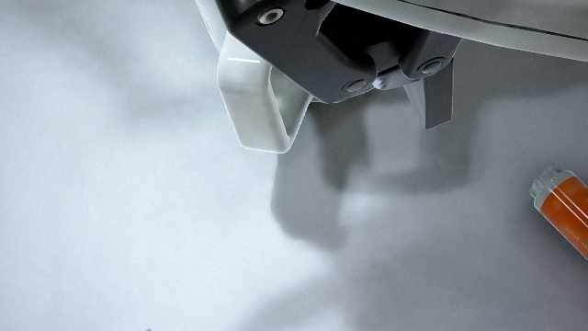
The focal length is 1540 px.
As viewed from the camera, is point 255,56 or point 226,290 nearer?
point 255,56

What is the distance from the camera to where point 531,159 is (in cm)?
48.9

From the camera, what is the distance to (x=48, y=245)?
489 mm

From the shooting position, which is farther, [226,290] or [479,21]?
[226,290]

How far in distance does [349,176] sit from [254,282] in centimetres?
4.7

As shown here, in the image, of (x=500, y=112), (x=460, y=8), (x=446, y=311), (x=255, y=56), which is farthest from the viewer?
(x=500, y=112)

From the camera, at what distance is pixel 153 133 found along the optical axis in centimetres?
50.5

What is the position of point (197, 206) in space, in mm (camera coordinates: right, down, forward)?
(-31, 13, 491)

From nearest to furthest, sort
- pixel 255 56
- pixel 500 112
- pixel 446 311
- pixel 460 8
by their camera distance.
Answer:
pixel 460 8 < pixel 255 56 < pixel 446 311 < pixel 500 112

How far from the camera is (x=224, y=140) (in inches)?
19.75

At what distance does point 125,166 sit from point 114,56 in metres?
0.043

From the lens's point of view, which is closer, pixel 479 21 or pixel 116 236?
pixel 479 21

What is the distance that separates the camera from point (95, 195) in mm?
496

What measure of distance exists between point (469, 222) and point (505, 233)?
0.012 metres

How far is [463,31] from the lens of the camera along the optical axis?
18.0 centimetres

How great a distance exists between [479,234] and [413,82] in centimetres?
12.3

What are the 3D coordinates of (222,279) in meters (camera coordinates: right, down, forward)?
(-0.022, 0.036, 0.478)

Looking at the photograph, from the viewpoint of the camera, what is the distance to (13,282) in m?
0.483

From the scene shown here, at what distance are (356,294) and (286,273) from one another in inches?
0.90

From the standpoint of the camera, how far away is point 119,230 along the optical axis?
1.604ft

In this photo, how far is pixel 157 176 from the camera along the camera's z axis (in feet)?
1.632

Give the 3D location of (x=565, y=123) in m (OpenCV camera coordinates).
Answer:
(0.087, -0.013, 0.494)

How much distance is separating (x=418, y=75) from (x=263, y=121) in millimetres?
105
